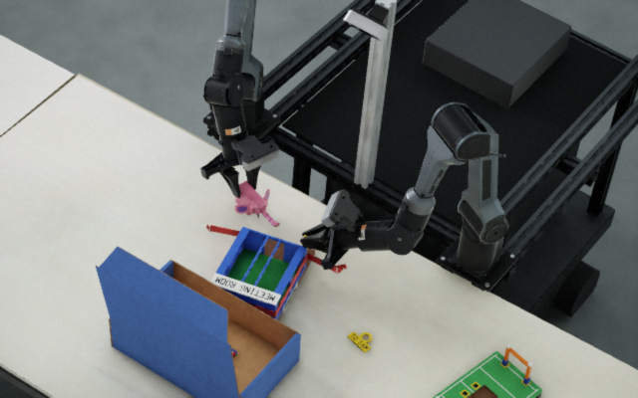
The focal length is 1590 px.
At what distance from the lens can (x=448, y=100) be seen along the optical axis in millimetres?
3513

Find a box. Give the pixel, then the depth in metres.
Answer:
(149,328), 2.844 metres

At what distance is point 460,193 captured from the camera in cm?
332.3

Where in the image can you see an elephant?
(247, 202)

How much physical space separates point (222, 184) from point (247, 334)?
40.0 centimetres

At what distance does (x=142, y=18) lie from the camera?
477.7 cm

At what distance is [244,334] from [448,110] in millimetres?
590

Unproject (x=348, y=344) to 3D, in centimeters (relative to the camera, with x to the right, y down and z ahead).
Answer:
(5.6, 27.7, 301.8)

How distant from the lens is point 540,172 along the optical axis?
131.76 inches

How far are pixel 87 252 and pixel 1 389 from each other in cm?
82.5

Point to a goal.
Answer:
[508,350]

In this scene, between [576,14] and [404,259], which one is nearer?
[404,259]

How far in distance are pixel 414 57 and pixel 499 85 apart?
231 mm

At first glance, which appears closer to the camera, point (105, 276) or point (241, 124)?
point (105, 276)

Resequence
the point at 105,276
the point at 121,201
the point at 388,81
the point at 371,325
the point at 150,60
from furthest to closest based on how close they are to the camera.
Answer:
the point at 150,60
the point at 388,81
the point at 121,201
the point at 371,325
the point at 105,276

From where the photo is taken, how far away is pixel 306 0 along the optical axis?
486.4cm

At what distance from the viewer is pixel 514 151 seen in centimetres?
341.8

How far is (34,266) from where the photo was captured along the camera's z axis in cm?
312.0

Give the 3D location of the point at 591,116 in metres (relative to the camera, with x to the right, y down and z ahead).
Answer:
(0.595, -0.179, 3.473)

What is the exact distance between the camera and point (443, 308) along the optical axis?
10.127ft
